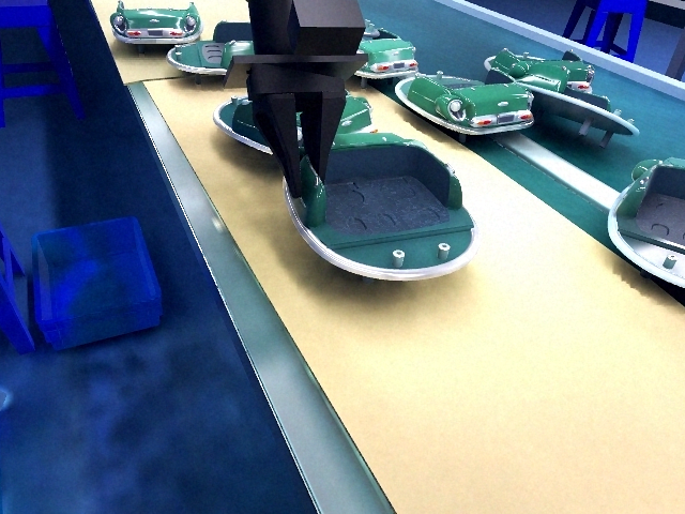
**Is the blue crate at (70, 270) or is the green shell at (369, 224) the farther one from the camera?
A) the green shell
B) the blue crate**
B) the blue crate

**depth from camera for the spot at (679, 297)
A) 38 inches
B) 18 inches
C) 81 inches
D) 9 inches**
B) 18 inches

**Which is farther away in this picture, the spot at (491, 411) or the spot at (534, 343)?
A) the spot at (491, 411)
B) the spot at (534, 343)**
B) the spot at (534, 343)

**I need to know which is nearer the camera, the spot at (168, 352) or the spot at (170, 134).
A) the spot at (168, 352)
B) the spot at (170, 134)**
B) the spot at (170, 134)

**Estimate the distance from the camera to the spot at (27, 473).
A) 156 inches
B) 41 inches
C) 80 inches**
B) 41 inches

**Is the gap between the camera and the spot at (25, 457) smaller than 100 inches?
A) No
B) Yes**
B) Yes

